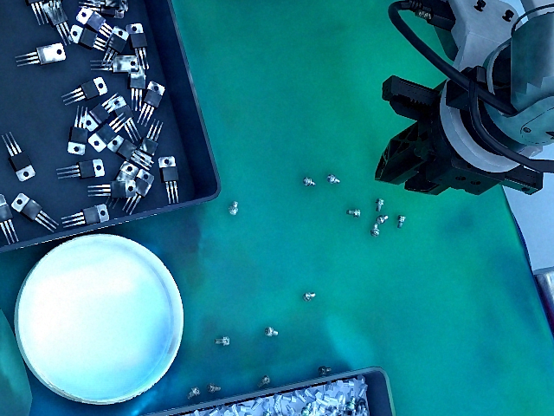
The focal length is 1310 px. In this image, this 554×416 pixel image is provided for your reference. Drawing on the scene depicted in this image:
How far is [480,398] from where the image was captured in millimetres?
861

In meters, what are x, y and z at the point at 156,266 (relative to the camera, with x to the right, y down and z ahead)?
(-0.072, 0.035, 0.778)

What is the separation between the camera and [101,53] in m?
0.789

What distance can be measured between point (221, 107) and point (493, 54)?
0.191 metres

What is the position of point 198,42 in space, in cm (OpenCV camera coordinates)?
(-4.9, -10.4, 81.9)

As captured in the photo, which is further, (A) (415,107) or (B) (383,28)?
(B) (383,28)

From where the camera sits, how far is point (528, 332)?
884 millimetres

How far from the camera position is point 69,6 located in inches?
30.93

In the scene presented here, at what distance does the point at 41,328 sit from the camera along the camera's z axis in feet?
2.464

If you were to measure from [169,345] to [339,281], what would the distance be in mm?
122

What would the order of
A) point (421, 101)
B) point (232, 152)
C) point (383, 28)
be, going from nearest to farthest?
point (421, 101), point (232, 152), point (383, 28)

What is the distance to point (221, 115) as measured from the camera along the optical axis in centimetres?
81.7

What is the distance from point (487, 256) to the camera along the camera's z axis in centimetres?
88.0

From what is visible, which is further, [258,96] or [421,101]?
[258,96]

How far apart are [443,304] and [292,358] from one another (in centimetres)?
11.5

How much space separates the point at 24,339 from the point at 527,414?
1.121 feet

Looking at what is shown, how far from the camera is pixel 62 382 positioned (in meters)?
0.751
